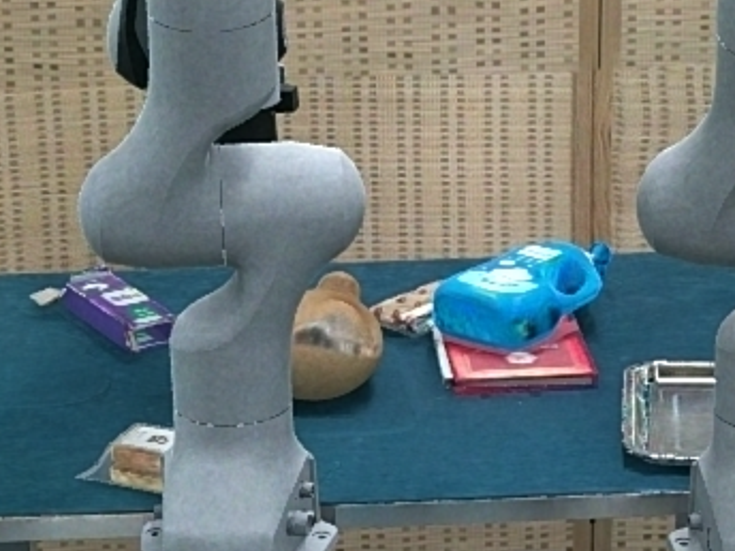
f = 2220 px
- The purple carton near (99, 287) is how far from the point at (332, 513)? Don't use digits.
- Sixty-eight centimetres
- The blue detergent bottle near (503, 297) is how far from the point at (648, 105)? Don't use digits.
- Seventy-two centimetres
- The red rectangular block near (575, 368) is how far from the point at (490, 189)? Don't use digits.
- Seventy-three centimetres
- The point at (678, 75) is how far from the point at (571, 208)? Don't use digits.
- Twenty-four centimetres
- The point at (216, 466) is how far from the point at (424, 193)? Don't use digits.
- One hundred nineteen centimetres
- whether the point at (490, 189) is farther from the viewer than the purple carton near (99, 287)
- Yes
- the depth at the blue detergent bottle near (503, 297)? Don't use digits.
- Two hundred fifty centimetres
